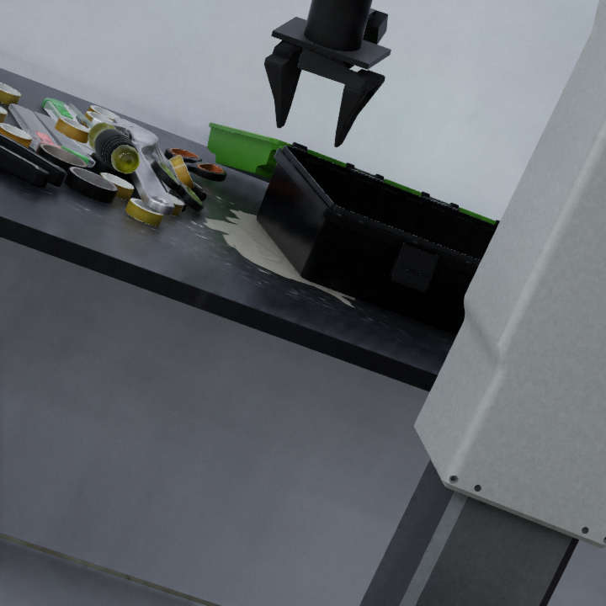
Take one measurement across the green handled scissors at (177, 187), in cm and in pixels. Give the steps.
Actual size ≈ 6.6 cm
Edge pixels: (156, 159), (197, 212)
Size in pixels = √((197 - 156)² + (212 - 159)²) = 67 px
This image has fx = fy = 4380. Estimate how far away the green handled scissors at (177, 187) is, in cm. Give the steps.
Depth = focal length × actual size / size in pixels = 4380 × 6.6 / 67 = 431.5 cm
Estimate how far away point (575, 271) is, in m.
3.72
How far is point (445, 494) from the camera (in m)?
3.80
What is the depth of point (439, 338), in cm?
422.0
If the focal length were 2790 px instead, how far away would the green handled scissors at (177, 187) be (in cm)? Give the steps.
Depth = focal length × actual size / size in pixels = 2790 × 6.6 / 67 = 274.8 cm
